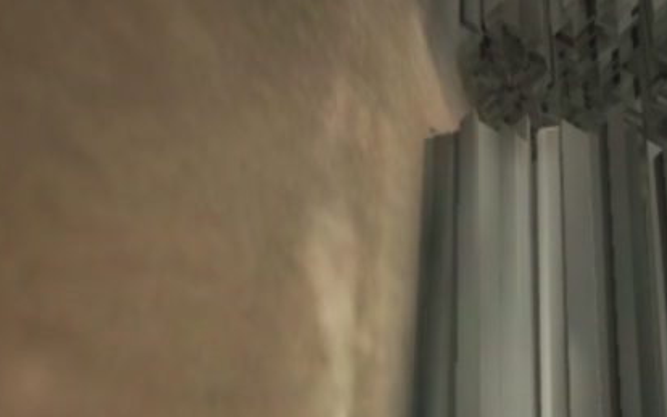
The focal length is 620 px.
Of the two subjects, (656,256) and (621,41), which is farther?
(621,41)

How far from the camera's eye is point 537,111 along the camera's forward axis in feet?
1.435

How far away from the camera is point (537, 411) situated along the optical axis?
0.906ft

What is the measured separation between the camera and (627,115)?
0.425m

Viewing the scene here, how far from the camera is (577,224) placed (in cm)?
28.6

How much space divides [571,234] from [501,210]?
3.6cm

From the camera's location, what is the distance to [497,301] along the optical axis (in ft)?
0.912

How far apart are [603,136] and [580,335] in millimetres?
108

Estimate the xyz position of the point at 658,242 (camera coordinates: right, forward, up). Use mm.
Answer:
(162, 284, -16)

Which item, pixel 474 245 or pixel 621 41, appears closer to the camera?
pixel 474 245

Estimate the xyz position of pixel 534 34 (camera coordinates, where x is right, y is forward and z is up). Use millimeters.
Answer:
(126, 375, 106)

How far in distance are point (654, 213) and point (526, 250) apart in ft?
0.231

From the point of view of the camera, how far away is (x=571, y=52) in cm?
38.7

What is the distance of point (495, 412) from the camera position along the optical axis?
10.10 inches

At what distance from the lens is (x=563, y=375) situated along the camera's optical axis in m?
0.261

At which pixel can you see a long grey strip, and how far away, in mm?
[430,284], 288 mm

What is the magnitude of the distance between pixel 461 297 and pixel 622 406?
0.085 metres
